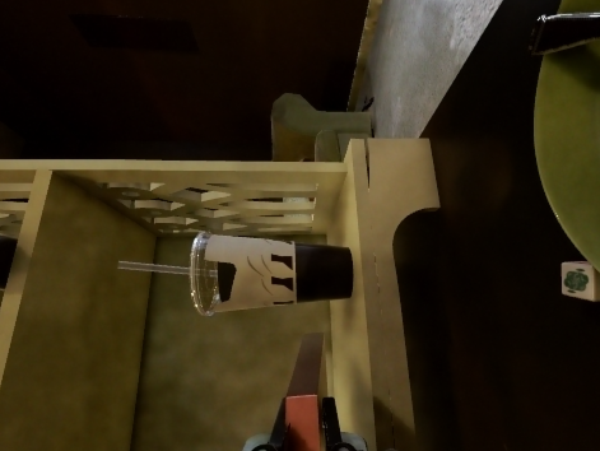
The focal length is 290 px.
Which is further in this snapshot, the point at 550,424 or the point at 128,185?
the point at 128,185

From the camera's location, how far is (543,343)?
0.155 meters

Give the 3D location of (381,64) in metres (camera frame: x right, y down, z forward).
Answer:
(0.504, -0.950, 1.749)

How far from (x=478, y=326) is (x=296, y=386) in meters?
0.159

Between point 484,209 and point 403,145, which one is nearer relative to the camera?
point 484,209

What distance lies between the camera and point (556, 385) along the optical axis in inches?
5.76

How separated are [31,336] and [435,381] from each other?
15.48 inches

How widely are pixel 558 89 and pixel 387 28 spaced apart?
1.844 metres

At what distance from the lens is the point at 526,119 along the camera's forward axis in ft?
0.567

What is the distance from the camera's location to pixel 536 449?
0.158 meters

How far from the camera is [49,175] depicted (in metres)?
0.319

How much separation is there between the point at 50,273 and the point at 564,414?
1.403 feet

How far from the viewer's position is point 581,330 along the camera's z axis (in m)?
0.133

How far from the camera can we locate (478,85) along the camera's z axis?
22.3cm

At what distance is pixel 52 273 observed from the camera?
0.313m

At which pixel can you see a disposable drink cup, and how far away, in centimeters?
[250,278], 28.3 centimeters

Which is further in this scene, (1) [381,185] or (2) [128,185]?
(2) [128,185]

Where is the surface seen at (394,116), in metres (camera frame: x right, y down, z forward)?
(0.512, -0.567, 1.526)
